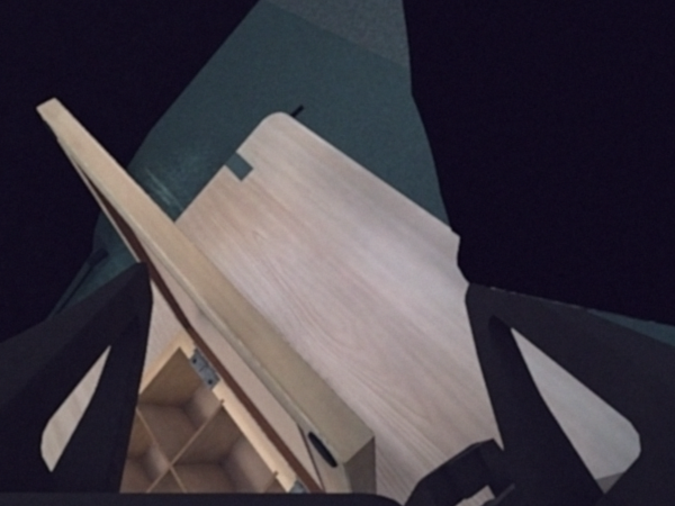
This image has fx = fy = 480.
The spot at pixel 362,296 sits 0.434 m from the camera.
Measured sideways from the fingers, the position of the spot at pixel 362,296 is 0.073 m to the right.
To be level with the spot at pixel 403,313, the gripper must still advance 0.194 m.
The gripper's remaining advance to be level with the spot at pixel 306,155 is 0.377 m.
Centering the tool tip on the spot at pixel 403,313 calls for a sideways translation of 0.104 m to the right.
